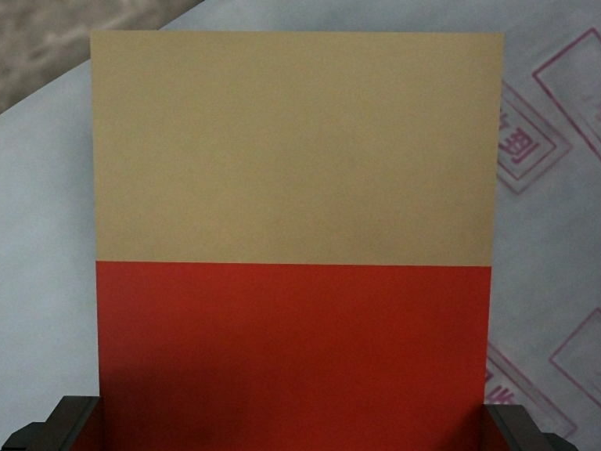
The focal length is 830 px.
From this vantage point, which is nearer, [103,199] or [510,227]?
[103,199]

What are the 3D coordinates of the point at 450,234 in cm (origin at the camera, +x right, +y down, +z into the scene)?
(2.6, 0.2, 14.5)

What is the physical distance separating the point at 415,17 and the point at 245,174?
3.26 inches

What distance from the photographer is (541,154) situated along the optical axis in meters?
0.21

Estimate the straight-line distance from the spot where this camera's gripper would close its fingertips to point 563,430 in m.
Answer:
0.10

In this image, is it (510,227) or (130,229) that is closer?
(130,229)

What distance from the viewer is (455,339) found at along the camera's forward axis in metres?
0.15

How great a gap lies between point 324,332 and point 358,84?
1.71 inches

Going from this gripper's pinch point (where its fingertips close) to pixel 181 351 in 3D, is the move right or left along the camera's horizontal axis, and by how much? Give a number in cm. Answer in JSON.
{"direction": "left", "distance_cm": 1.9}

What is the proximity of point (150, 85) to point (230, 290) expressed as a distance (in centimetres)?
3.8

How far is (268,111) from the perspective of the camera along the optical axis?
141 mm

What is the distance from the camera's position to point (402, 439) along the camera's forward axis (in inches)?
5.95

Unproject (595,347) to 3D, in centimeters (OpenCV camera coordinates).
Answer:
(7.6, 3.1, 21.9)

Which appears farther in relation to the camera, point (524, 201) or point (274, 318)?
point (524, 201)

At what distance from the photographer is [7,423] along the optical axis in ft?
0.70

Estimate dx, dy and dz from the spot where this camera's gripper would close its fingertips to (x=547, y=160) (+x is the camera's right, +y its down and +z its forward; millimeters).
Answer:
(63, -57, 58)

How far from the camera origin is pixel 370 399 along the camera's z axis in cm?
15.0

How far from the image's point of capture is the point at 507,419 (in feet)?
0.46

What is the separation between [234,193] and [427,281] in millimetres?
37

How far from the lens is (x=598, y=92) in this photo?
208mm

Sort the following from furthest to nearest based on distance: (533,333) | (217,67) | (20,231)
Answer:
(533,333), (20,231), (217,67)

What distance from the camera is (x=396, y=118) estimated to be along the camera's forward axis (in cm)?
14.1

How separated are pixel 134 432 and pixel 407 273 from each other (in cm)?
5.7

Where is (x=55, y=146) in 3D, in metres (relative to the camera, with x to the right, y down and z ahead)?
(-0.056, -0.018, 0.188)

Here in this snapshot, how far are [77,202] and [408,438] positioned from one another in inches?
3.61

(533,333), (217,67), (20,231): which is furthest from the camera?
(533,333)
